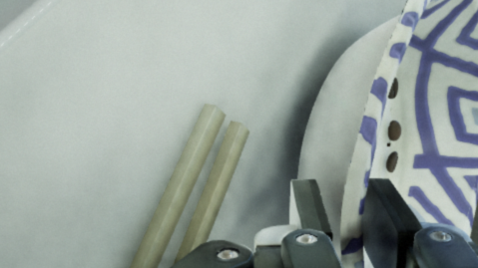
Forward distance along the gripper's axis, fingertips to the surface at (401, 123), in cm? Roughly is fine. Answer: Approx. 10 centimetres
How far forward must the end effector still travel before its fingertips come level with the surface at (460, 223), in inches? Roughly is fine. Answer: Approx. 3 inches
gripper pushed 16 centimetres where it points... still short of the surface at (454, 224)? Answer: Nope
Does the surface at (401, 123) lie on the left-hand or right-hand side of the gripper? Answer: Right
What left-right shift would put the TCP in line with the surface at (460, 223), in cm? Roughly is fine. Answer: Right by 8 centimetres
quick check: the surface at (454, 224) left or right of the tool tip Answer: Right
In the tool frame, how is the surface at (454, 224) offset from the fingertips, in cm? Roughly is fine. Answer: Right by 7 centimetres; down by 4 centimetres; forward by 8 centimetres
